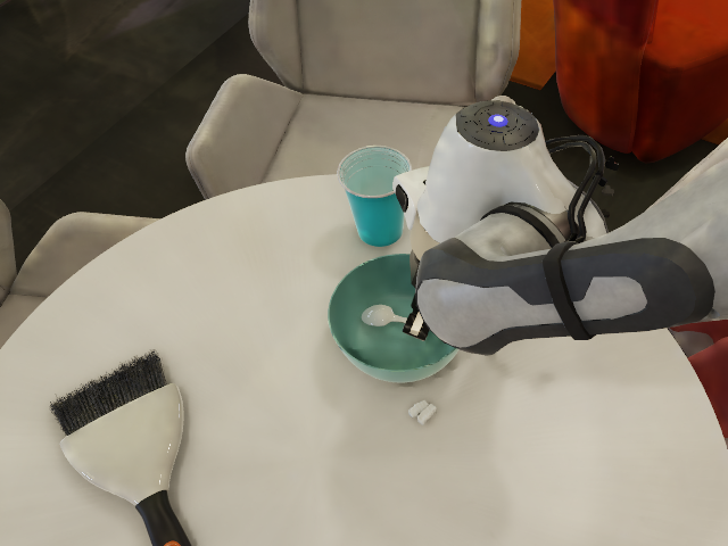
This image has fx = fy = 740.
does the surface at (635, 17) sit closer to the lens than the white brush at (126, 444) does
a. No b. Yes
a
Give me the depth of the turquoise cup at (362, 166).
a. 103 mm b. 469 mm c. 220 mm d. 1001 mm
d
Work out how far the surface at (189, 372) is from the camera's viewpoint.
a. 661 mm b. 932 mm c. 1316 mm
b
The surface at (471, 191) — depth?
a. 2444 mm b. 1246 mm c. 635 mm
c
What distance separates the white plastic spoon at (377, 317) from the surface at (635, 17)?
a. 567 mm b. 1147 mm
b
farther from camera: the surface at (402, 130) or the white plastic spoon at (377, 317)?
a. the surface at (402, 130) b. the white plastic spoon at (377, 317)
a
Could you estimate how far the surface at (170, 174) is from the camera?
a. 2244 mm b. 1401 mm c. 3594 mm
a
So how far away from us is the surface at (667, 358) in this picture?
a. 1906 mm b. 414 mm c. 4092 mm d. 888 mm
d
